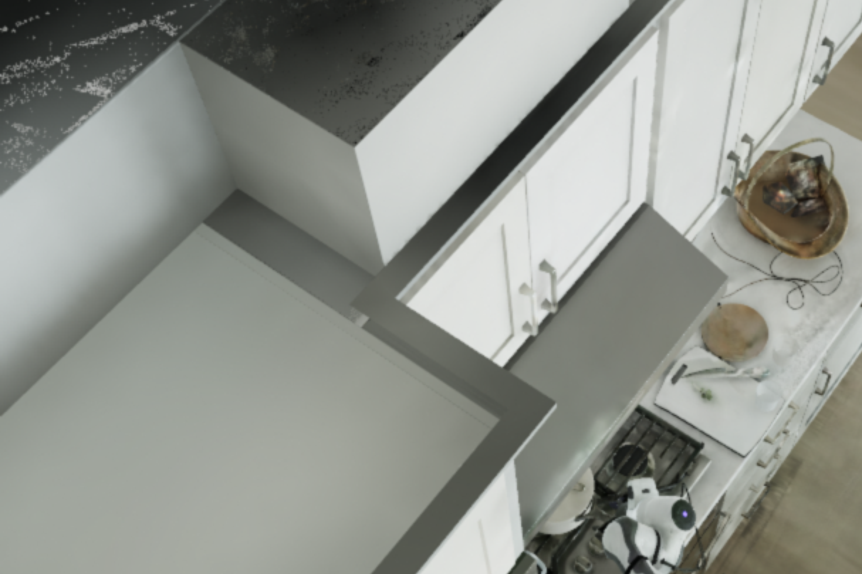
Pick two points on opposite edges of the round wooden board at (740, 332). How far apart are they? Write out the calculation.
Real span ≈ 18.5 cm
Edges: (701, 332), (768, 332)
Span in the image = 768 - 701 = 67 px
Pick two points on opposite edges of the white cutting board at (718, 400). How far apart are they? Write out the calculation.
Real span ≈ 31.2 cm
Edges: (669, 370), (768, 430)
Span in the image = √((768 - 669)² + (430 - 370)²) = 116 px
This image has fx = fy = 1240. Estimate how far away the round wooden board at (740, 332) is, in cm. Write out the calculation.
Distance from the camera = focal length × real span / span in the image = 1240 × 18.5 / 67 = 342.4 cm
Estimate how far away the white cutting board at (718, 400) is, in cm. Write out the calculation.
Distance from the camera = focal length × real span / span in the image = 1240 × 31.2 / 116 = 333.5 cm
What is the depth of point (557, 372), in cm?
238.0
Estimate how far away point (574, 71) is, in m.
1.921
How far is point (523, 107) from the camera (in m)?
1.857
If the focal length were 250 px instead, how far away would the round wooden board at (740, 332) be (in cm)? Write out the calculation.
Distance from the camera = focal length × real span / span in the image = 250 × 18.5 / 67 = 69.0 cm
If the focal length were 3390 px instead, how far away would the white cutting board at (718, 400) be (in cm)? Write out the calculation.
Distance from the camera = focal length × real span / span in the image = 3390 × 31.2 / 116 = 911.8 cm
